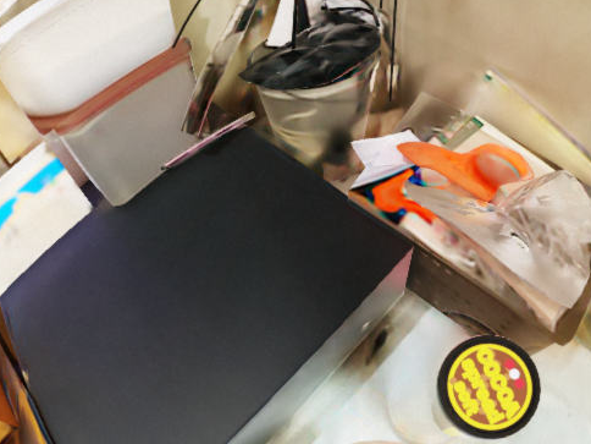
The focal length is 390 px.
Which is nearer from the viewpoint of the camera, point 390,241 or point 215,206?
point 390,241

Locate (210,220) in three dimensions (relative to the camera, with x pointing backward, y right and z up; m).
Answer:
(-0.433, -0.094, 0.002)

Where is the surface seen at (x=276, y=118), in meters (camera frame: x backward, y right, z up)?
(-0.502, -0.027, 0.134)

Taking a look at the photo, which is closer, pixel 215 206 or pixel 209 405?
pixel 209 405

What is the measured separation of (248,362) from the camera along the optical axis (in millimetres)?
331

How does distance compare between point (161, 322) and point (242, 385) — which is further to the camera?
point (161, 322)

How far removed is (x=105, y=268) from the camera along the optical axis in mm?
416

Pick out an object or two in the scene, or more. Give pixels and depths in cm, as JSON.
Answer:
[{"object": "black box", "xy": [163, 339], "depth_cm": 35.5}, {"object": "grey tub", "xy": [131, 152], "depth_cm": 43.9}, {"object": "white box", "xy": [20, 220], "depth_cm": 40.2}]

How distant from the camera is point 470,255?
0.346 meters

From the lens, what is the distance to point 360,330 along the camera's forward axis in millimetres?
406

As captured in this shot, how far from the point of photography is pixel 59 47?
0.308m

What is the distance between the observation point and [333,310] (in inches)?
13.75

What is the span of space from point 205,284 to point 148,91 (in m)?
0.223

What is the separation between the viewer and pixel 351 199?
1.346 ft

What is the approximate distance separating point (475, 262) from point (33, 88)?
17.90 inches

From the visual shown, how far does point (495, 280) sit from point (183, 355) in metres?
0.298

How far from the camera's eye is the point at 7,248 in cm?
40.4

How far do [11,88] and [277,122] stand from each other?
32.7cm
